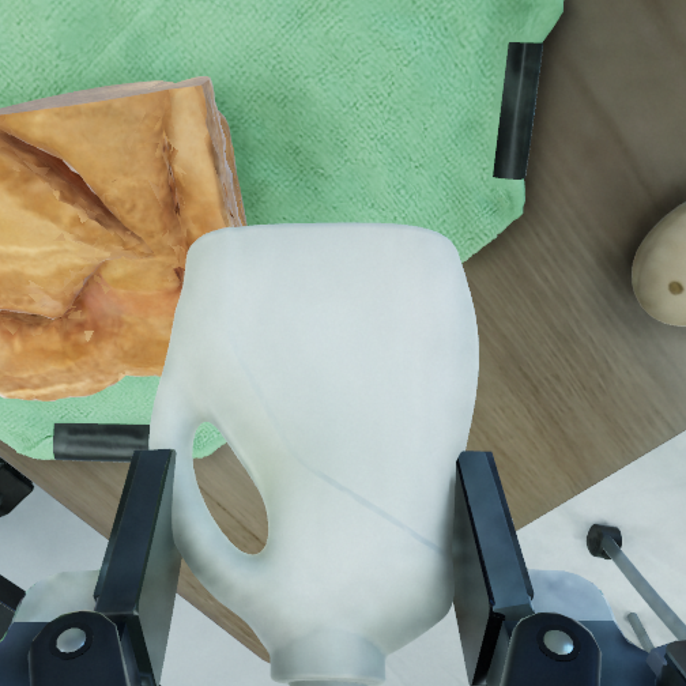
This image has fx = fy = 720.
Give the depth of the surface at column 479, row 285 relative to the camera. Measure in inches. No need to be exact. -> Maybe 12 in.
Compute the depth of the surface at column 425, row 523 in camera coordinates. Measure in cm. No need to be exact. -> I'd estimate 12 cm.
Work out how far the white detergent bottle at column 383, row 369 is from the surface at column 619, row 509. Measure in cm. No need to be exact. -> ~127 cm
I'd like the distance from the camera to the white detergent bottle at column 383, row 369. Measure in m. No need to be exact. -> Its depth is about 0.13 m.
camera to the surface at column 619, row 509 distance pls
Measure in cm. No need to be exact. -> 127 cm, roughly.
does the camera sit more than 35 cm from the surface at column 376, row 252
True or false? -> false
